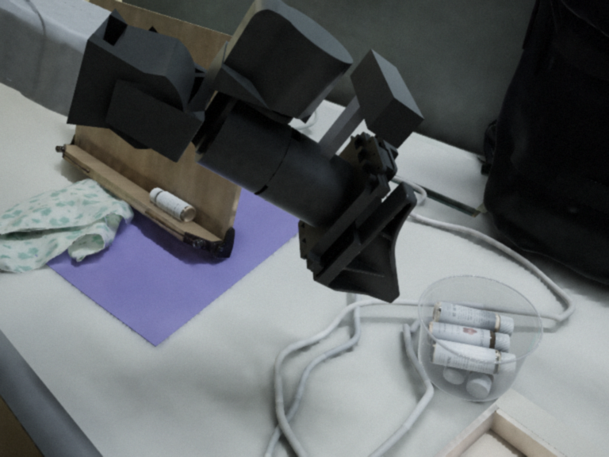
Is the patterned cloth at <32, 223> in front of point <72, 99>, as seen from the camera? Reply YES or NO. -> NO
Which one's further back, point <49, 24> or point <558, 141>? -> Point <558, 141>
What's the z-distance of the white cable at <358, 335> from the camera? -> 552 mm
Of the two, point <539, 92> and point <223, 364>, which is closest to the camera? -> Point <223, 364>
Check if point <434, 414> is closer to camera than point <216, 330>. Reply YES or NO. -> YES
